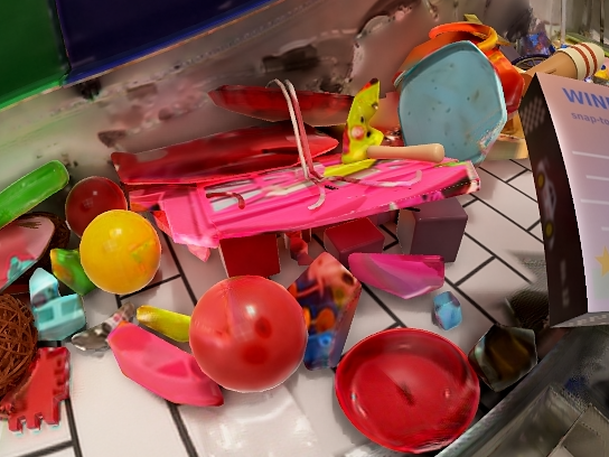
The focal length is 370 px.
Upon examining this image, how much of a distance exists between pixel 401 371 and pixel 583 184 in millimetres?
148

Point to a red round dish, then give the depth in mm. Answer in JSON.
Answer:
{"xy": [410, 373], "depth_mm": 209}

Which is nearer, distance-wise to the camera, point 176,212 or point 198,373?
point 198,373

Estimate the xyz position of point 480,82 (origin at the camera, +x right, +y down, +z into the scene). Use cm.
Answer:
(15.3, -12.4, 27.7)

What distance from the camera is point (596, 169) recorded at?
0.131m

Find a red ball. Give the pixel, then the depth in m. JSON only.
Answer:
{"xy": [262, 329], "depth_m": 0.173}

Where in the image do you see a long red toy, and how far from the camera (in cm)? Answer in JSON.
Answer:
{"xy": [155, 165], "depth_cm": 31.0}

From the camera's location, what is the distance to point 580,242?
120 mm

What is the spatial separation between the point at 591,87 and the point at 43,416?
38.0 centimetres

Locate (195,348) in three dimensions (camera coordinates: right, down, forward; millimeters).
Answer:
(-56, 63, 180)

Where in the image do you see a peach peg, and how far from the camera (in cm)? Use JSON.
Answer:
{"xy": [406, 154], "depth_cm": 27.0}

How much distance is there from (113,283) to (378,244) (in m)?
0.200

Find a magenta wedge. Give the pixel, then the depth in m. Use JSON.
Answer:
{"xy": [386, 272], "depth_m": 0.242}

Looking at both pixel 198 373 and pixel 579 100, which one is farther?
pixel 198 373

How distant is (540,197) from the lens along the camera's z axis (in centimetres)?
15.8

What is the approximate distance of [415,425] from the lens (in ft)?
0.598

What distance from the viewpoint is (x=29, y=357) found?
196 millimetres

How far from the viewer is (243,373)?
171 millimetres

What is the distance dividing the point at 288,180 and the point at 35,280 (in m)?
0.222

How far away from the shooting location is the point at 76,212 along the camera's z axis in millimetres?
277

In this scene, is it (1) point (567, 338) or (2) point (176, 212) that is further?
(2) point (176, 212)

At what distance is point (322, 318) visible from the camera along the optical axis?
23.0 cm
